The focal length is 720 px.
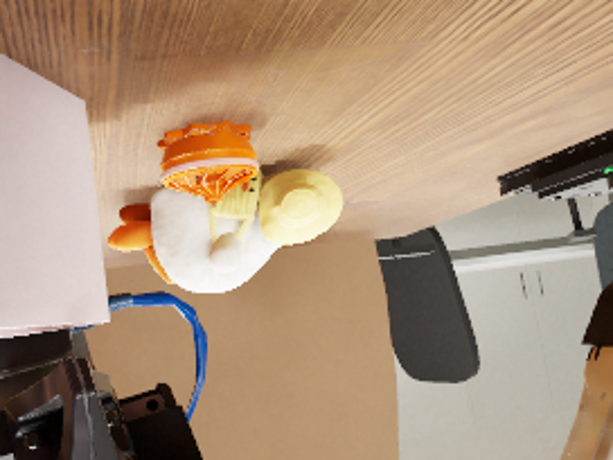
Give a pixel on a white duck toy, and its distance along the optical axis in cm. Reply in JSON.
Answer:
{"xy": [285, 215], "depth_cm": 44.9}

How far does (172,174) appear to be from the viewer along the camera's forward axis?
13.99 inches

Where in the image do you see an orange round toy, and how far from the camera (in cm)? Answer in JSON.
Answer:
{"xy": [190, 167], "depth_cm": 34.9}

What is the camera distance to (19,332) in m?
0.291

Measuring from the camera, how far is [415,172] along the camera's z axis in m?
0.586

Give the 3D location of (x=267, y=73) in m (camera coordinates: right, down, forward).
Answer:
(-0.018, -0.066, 0.301)

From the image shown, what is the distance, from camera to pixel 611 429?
46.9 centimetres

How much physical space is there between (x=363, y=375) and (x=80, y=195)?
0.793 m

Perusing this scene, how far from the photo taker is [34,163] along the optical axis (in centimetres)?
24.4

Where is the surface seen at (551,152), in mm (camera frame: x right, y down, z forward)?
(187, -62, 589)

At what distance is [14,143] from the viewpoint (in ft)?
0.764

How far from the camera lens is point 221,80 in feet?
0.982

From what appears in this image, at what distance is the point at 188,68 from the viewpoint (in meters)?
0.280
